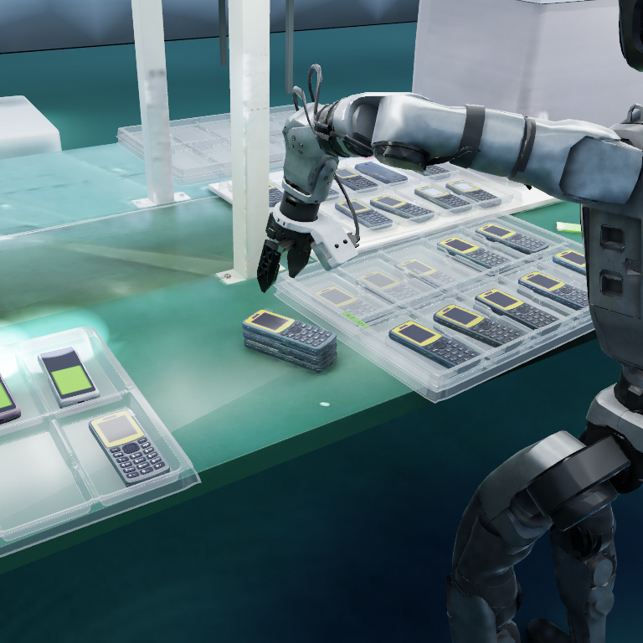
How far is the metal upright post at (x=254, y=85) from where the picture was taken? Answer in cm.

about 108 centimeters

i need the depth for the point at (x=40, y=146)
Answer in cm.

about 210 centimeters

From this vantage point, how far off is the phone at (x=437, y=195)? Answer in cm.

about 149 centimeters

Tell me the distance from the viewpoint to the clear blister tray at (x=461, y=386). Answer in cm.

about 96 centimeters

